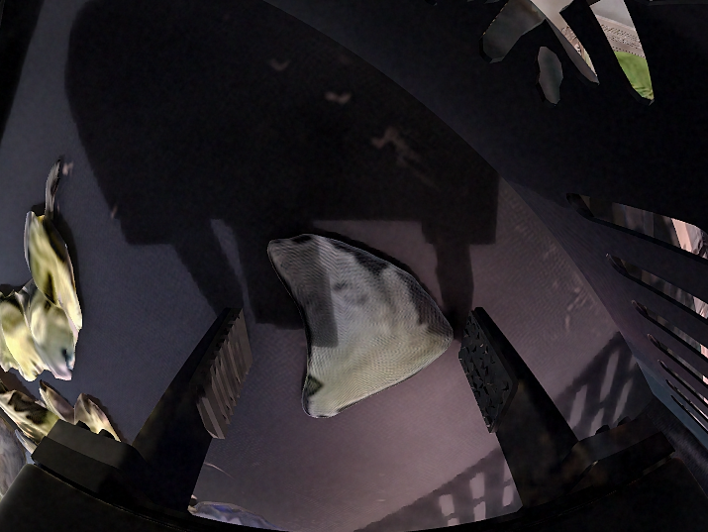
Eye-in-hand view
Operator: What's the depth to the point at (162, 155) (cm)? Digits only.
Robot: 9.3
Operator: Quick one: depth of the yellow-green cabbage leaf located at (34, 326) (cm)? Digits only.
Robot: 10.3
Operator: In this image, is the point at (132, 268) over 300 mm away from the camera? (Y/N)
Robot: N
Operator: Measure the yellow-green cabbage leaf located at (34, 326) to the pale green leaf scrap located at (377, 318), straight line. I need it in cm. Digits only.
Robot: 18.2
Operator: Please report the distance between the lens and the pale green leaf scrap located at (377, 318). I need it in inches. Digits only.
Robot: 4.2
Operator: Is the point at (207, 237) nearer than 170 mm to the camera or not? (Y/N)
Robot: Y
